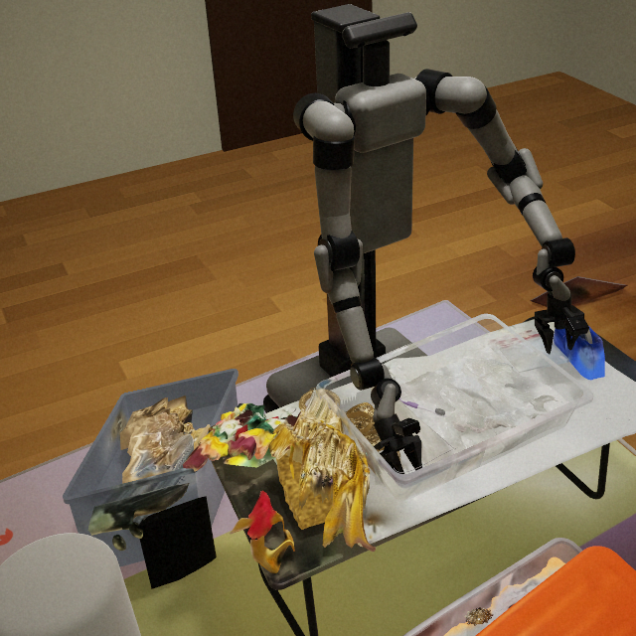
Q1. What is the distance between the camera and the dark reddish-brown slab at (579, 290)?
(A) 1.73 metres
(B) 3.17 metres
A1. (B) 3.17 metres

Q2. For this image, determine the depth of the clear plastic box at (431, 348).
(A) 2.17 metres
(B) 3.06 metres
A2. (A) 2.17 metres

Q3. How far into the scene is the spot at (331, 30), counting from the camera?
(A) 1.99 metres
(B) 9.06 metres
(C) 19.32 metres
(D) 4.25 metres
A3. (A) 1.99 metres

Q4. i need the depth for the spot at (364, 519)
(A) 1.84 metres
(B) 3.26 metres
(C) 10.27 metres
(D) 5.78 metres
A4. (A) 1.84 metres

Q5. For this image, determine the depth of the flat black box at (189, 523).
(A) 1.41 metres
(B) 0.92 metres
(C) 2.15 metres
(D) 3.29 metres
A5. (C) 2.15 metres

